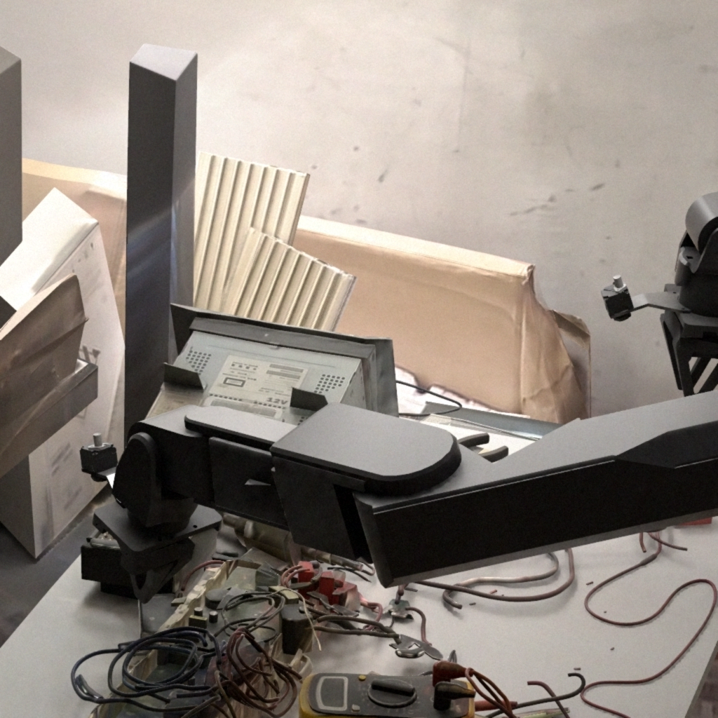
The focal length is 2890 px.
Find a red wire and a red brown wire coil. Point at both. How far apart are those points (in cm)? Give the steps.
Red wire: at (625, 682), depth ≈ 262.2 cm
Red brown wire coil: at (238, 665), depth ≈ 251.1 cm
Difference across the image ≈ 34.7 cm
Depth difference = 262.2 - 251.1 = 11.1 cm
Distance = sqrt(difference across the image^2 + depth difference^2) = sqrt(34.7^2 + 11.1^2) = 36.4 cm
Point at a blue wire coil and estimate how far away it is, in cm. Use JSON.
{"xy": [195, 707], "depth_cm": 240.9}
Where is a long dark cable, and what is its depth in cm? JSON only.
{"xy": [489, 580], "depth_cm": 278.0}
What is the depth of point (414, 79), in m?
3.704
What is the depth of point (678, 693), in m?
2.613
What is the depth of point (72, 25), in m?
3.913
